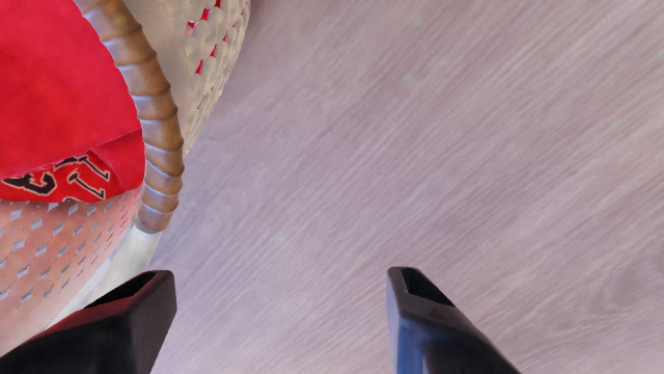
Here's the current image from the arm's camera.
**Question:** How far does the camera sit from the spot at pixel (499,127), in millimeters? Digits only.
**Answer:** 302

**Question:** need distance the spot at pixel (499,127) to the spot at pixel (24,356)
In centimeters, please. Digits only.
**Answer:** 26.2

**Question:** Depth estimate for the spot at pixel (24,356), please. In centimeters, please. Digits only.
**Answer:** 7.7

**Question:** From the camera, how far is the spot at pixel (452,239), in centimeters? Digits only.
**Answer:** 34.4

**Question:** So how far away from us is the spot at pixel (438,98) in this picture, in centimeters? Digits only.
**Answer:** 30.1

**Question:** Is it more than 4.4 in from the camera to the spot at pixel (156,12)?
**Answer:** yes

